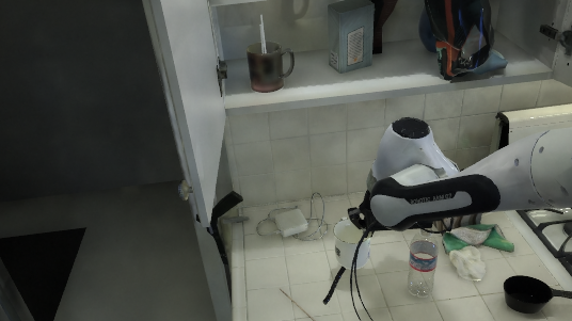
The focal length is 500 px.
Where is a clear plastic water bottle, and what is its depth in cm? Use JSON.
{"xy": [426, 254], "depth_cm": 110.4}
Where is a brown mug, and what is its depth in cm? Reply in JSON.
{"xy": [266, 71], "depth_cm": 107.1}
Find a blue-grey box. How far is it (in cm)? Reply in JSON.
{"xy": [348, 57], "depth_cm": 113.2}
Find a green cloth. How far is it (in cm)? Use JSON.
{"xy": [470, 238], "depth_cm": 132.4}
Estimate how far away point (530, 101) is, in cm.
143.5
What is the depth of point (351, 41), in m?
1.114
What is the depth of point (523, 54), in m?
1.142
